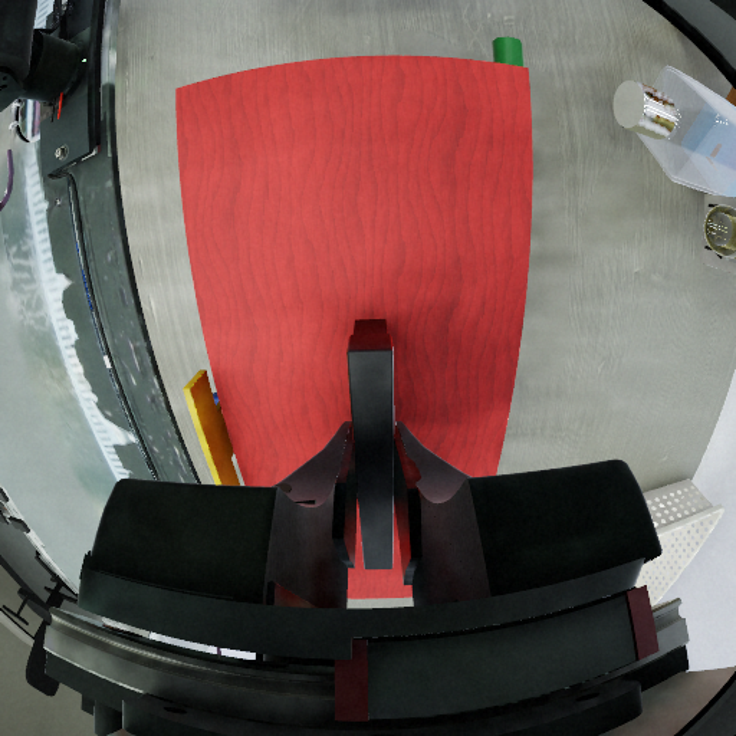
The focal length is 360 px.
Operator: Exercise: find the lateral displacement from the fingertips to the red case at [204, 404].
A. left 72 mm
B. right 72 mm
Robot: A. left 72 mm
